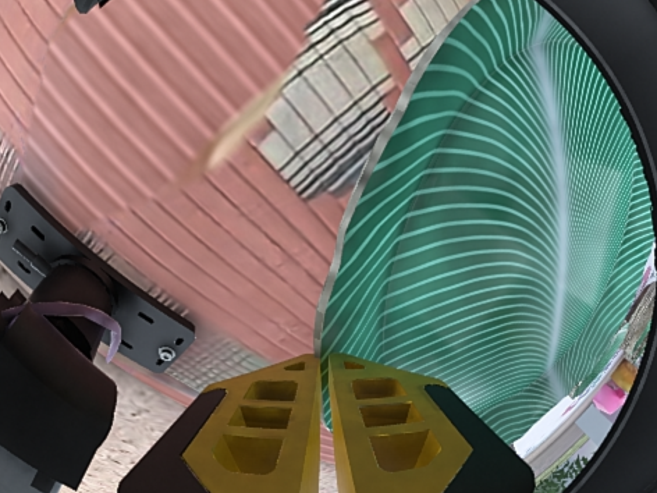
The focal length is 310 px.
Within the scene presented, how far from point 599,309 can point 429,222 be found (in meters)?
0.246

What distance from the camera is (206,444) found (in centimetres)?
4.1

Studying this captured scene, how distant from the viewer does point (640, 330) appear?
2.315 ft

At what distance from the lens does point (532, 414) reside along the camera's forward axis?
204 millimetres

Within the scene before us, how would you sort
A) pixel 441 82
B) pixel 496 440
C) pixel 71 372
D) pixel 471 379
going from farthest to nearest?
pixel 471 379, pixel 71 372, pixel 441 82, pixel 496 440

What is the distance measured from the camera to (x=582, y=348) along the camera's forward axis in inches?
8.24

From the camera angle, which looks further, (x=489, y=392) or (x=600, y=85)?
(x=489, y=392)

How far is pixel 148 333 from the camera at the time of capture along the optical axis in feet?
0.721

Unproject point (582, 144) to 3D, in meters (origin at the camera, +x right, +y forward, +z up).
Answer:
(0.140, 0.122, 0.053)

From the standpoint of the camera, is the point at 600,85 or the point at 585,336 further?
the point at 585,336

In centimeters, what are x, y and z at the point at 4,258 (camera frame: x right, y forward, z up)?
(-26.3, 15.3, -1.7)

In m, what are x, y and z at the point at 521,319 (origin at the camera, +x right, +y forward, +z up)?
(0.115, 0.158, -0.046)

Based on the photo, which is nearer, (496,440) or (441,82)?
(496,440)

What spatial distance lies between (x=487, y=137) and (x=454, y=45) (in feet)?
0.167

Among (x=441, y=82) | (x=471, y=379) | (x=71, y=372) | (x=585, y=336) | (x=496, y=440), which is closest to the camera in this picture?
(x=496, y=440)

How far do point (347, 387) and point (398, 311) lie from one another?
0.064 m

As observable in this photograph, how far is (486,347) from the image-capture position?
6.17 inches

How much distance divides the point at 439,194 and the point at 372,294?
1.71 inches

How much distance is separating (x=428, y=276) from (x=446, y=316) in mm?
28

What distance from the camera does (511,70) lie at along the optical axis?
9.5 cm

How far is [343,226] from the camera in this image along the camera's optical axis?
7.5cm

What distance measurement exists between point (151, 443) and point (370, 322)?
0.395 m

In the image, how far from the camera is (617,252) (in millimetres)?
192
